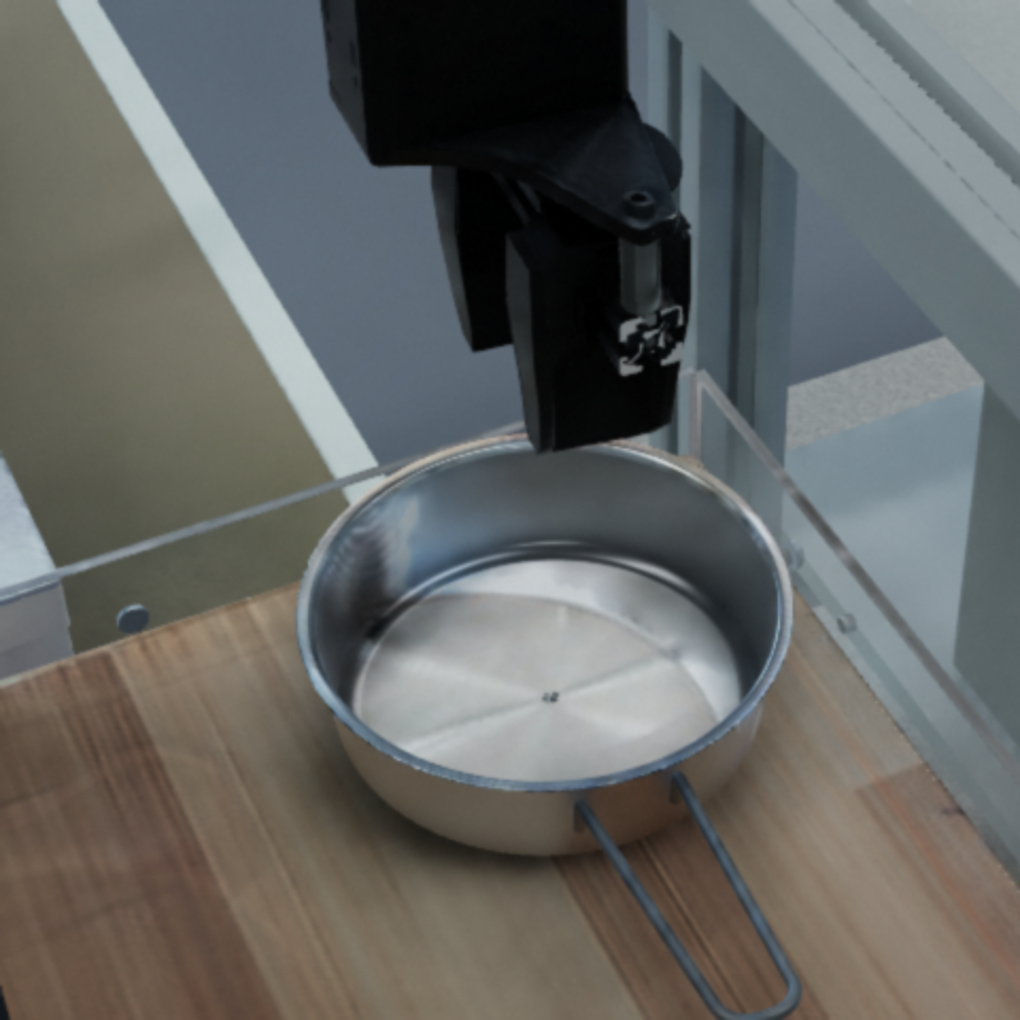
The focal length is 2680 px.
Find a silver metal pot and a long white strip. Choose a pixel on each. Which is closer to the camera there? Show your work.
Silver metal pot: at (451, 695), depth ≈ 54.5 cm
Long white strip: at (256, 298), depth ≈ 75.8 cm
Compare the depths: 54.5 < 75.8
Answer: silver metal pot
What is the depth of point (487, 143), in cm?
44.4
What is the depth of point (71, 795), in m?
0.526
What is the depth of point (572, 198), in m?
0.433
